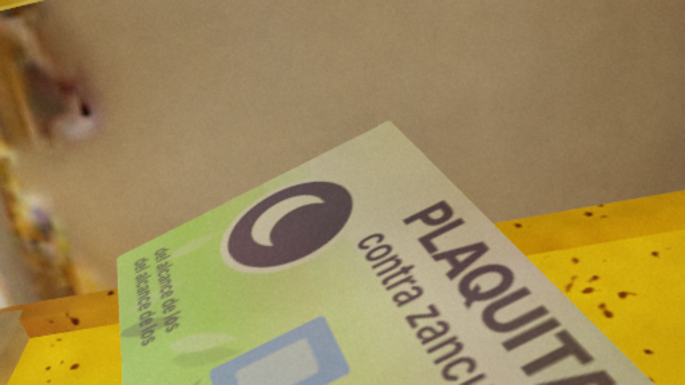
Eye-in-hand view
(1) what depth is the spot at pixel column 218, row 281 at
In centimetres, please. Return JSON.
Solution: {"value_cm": 15.5}
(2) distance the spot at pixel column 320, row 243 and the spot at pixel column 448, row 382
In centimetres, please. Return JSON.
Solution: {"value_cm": 5.3}
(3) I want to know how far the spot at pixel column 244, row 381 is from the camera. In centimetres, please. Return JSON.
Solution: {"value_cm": 12.4}
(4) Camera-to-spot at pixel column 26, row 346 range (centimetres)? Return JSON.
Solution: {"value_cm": 24.0}
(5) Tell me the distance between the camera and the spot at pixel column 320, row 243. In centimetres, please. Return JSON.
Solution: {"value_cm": 15.3}
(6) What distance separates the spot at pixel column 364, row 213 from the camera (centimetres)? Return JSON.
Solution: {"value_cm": 15.7}
